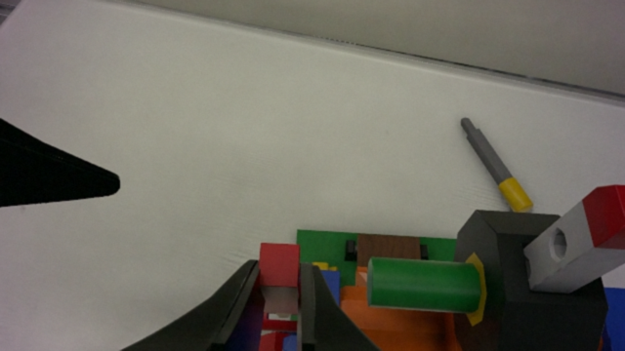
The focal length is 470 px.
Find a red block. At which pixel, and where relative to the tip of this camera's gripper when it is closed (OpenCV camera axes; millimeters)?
(279, 301), offset (-1, 17, 9)

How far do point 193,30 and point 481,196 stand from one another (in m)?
0.38

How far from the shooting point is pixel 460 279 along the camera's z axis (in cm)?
14.6

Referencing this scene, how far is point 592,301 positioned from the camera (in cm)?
12.7

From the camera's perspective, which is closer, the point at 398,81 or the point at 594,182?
the point at 594,182

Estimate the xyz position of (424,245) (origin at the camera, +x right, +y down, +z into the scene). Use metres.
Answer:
(0.097, 0.061, 0.407)

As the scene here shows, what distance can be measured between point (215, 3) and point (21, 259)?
0.36 m

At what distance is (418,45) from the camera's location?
561 mm

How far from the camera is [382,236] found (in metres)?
0.41

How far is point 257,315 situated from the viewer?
0.13m

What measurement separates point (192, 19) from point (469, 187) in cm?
38.4

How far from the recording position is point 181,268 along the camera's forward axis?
41.9cm

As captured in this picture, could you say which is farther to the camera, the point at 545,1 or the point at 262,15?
the point at 262,15

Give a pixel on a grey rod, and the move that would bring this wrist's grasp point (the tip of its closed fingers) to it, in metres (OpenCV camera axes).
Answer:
(491, 162), offset (0.189, -0.037, 0.327)

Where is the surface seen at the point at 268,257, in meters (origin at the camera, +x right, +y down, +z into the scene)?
(-0.013, 0.024, 0.137)

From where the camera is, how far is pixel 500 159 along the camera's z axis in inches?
18.50

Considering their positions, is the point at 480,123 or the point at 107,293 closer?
the point at 107,293

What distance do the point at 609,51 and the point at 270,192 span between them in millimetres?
397

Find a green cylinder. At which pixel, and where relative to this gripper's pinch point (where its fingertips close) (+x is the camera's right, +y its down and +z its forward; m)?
(442, 292), offset (0.050, 0.013, 0.003)

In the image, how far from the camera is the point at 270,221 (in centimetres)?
44.4
